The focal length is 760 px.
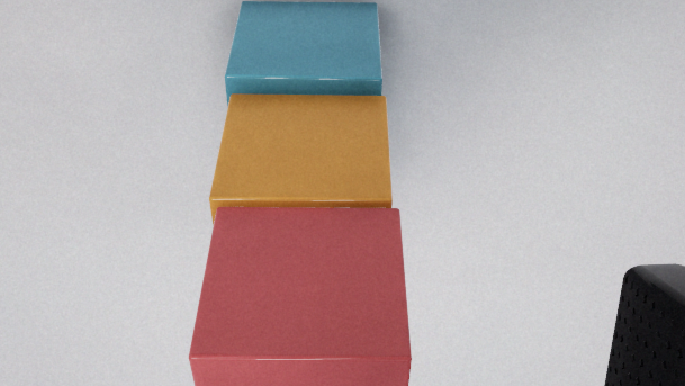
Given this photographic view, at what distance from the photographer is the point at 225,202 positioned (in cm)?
16.5

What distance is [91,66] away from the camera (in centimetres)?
23.6

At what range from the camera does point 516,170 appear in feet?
0.866

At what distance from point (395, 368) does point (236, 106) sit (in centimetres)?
8.3

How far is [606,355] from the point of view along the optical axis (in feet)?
1.102

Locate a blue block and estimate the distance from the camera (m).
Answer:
[264,35], 0.206 m

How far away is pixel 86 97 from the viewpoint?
0.801 feet

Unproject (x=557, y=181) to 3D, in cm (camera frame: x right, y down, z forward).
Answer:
(7.6, -0.4, 26.7)

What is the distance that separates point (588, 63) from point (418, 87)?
5.3 centimetres

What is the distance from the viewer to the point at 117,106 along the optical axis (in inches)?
9.70

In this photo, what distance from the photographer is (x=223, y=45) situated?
0.757 feet

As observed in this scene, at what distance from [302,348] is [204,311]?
21 millimetres

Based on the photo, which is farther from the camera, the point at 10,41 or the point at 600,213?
the point at 600,213

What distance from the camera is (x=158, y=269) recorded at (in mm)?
300

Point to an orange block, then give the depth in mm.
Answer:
[307,145], 178 mm

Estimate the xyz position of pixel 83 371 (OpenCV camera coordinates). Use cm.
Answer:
(-11.9, 8.3, 34.8)

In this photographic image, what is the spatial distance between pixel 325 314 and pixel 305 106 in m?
0.065

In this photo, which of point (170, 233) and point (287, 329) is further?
point (170, 233)

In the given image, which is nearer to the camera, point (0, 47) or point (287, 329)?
point (287, 329)
